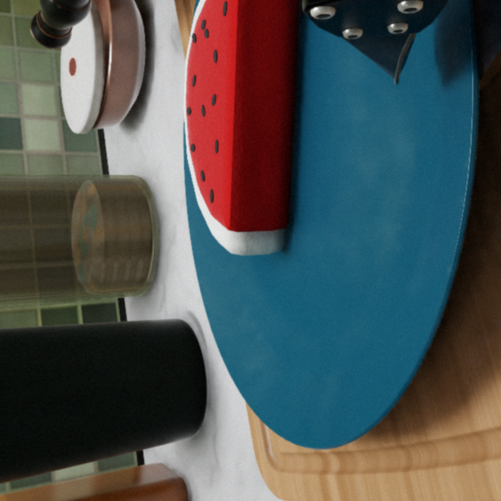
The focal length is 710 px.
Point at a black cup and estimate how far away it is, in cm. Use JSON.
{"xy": [107, 376], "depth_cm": 42.4}
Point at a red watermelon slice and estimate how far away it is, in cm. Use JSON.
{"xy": [259, 35], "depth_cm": 28.6}
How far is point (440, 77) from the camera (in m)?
0.206
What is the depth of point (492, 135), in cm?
22.3
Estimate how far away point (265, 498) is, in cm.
39.1
